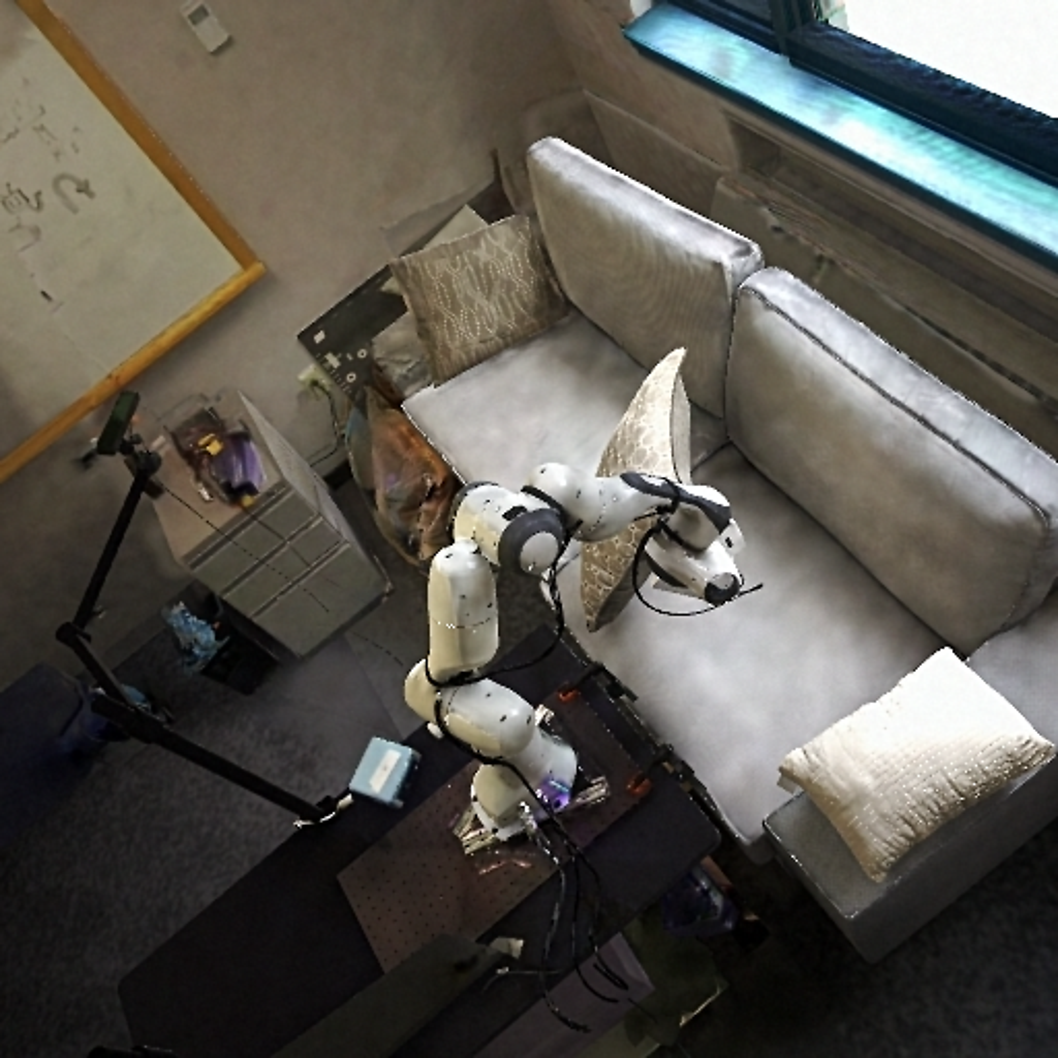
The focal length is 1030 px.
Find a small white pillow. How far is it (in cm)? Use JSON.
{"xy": [879, 780], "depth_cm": 188.8}
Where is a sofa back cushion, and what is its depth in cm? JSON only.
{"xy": [937, 494], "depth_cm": 204.5}
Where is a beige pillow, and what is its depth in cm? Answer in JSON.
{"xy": [455, 313], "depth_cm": 305.6}
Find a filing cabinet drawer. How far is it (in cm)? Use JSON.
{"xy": [302, 625], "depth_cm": 331.0}
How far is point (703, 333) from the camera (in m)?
2.583
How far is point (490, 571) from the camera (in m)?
1.616
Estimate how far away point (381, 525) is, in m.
3.286
